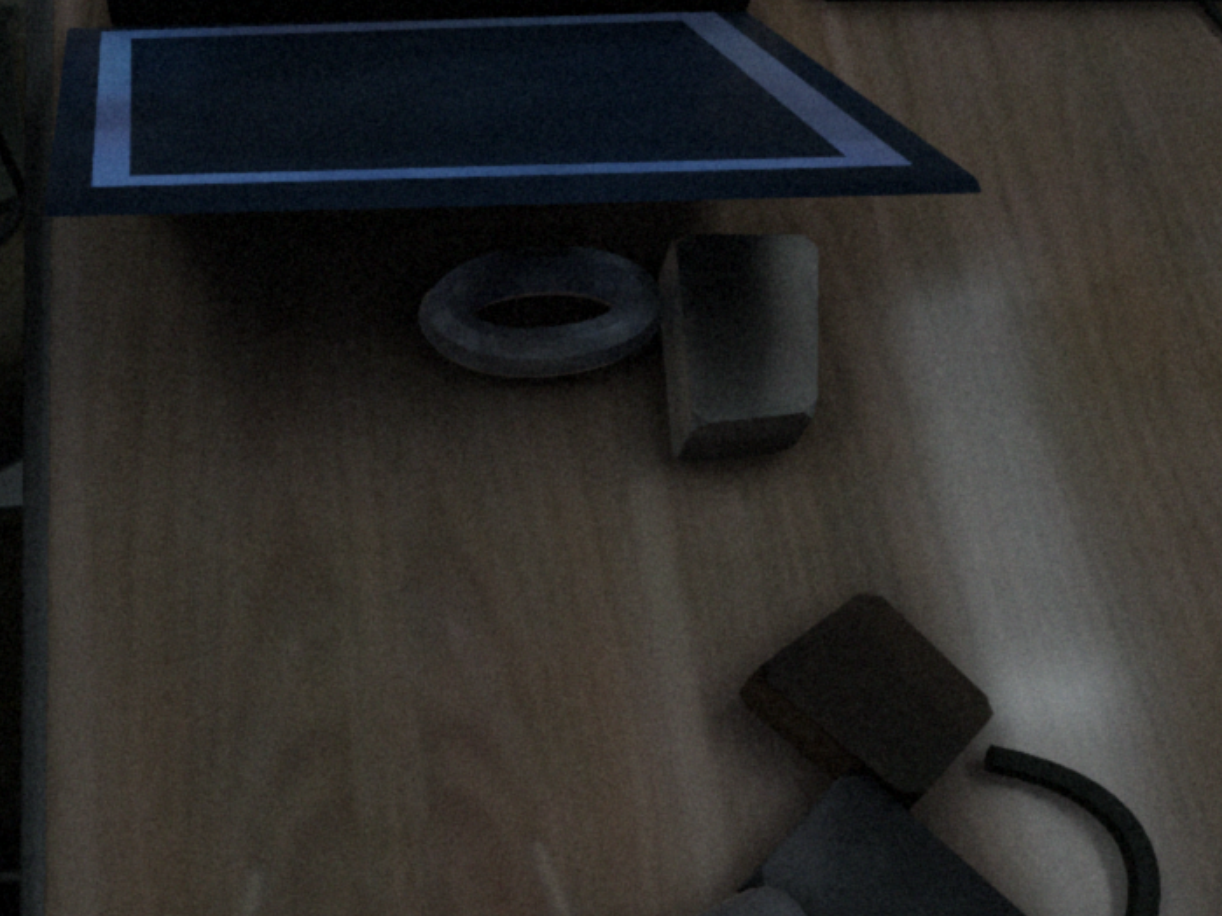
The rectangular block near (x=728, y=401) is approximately 2.1 inches in width.
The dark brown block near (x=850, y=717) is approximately 2.2 inches in width.
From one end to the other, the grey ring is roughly 3.3 inches.
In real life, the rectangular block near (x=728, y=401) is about 3.0 inches long.
